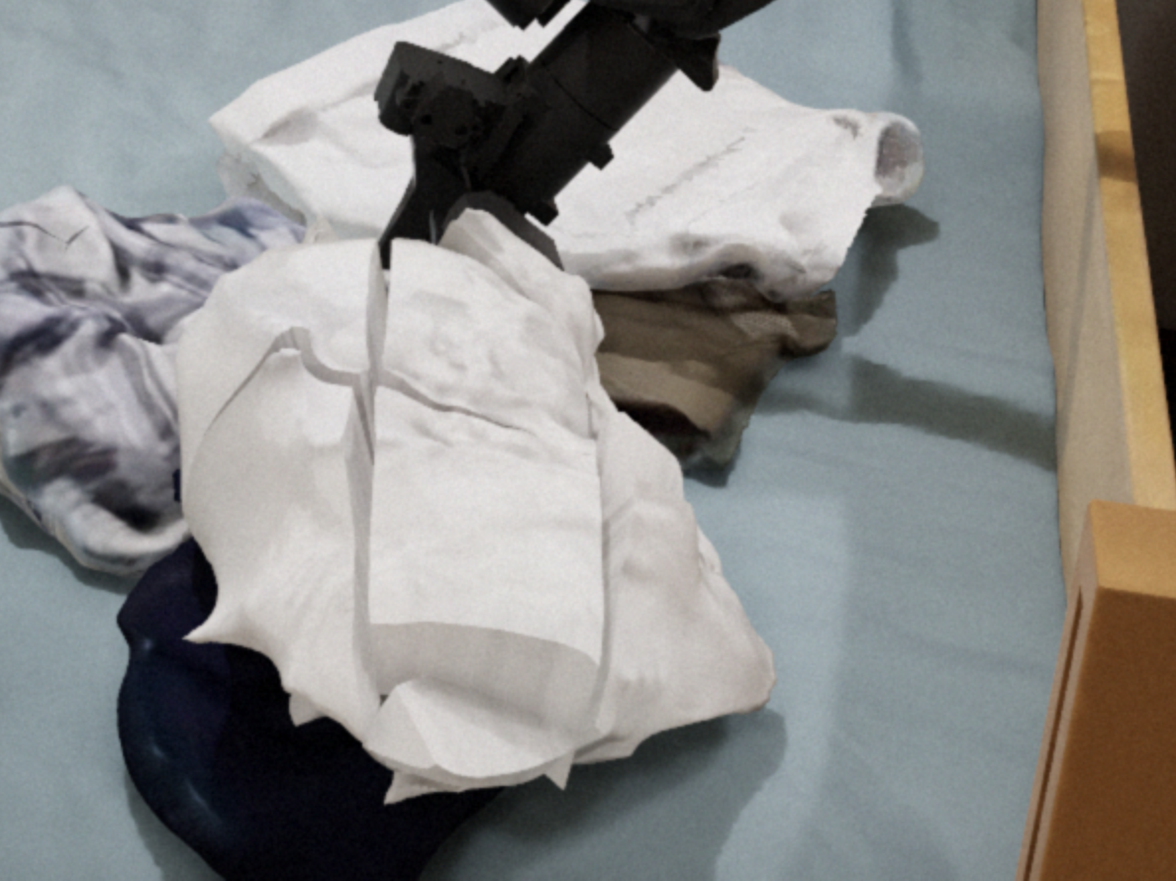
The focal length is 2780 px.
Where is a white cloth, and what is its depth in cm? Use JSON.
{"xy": [319, 501], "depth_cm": 110.8}
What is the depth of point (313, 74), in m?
1.612
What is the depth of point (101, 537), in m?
1.286
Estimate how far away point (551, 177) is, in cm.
140.4
